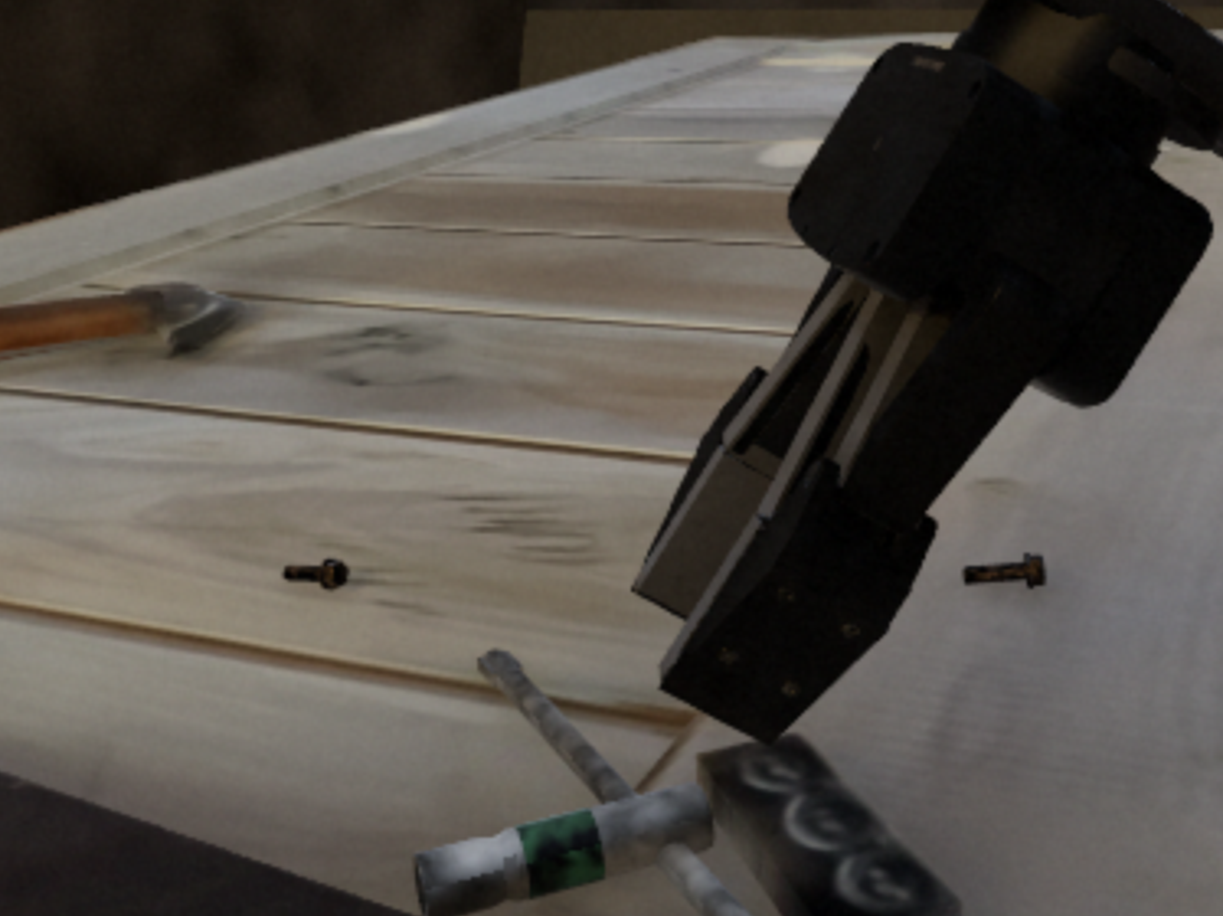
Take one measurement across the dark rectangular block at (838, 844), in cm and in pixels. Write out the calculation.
True span ≈ 3.0 cm
Edges: (768, 894), (882, 814)
Span in pixels = sqrt((882 - 768)^2 + (894 - 814)^2) = 139 px
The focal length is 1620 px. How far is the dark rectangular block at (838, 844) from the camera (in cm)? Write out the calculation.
Depth = focal length * true span / span in pixels = 1620 * 3.0 / 139 = 35.0 cm
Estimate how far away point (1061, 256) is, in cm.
29.7
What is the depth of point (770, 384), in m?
0.351
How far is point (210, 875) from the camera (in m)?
0.363
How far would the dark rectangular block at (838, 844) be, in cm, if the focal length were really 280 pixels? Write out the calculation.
Depth = focal length * true span / span in pixels = 280 * 3.0 / 139 = 6.0 cm
